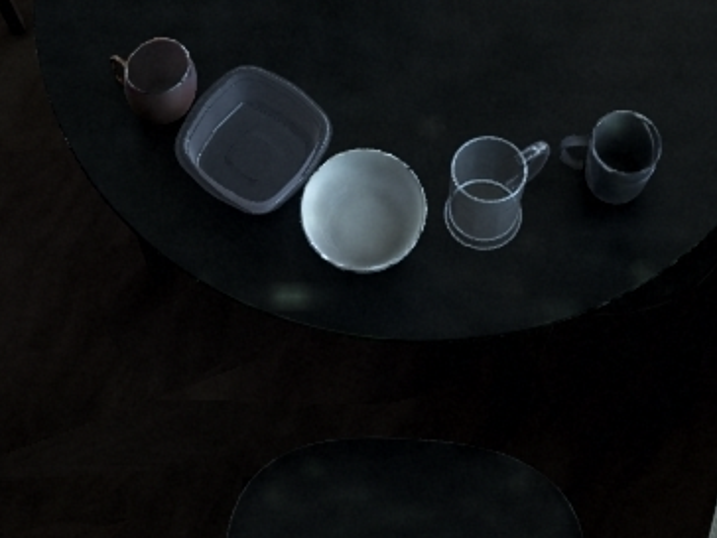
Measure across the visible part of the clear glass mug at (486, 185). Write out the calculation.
Actual span ≈ 8.7 cm
Endpoints: (451, 171), (519, 199)
Span in pixels = √((519 − 451)² + (199 − 171)²) = 74 px
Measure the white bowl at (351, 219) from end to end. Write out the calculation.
Actual span ≈ 15.6 cm
Endpoints: (319, 254), (407, 165)
Span in pixels = √((407 − 319)² + (254 − 165)²) = 125 px
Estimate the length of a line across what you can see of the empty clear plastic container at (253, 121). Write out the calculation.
Actual span ≈ 18.3 cm
Endpoints: (214, 196), (290, 82)
Span in pixels = √((290 − 214)² + (196 − 82)²) = 137 px
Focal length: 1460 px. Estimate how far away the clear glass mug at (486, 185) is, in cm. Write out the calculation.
Depth = focal length × actual span / span in pixels = 1460 × 8.7 / 74 = 171.6 cm
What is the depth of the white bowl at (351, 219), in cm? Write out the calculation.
Depth = focal length × actual span / span in pixels = 1460 × 15.6 / 125 = 182.2 cm
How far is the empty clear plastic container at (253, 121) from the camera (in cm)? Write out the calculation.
Depth = focal length × actual span / span in pixels = 1460 × 18.3 / 137 = 195.0 cm
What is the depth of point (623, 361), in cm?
252.0
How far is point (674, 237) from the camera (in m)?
1.834
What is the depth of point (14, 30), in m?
2.878
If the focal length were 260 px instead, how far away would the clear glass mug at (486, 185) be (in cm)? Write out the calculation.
Depth = focal length × actual span / span in pixels = 260 × 8.7 / 74 = 30.6 cm
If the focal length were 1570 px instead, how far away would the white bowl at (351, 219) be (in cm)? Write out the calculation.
Depth = focal length × actual span / span in pixels = 1570 × 15.6 / 125 = 195.9 cm
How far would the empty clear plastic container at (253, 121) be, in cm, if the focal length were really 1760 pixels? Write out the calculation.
Depth = focal length × actual span / span in pixels = 1760 × 18.3 / 137 = 235.1 cm
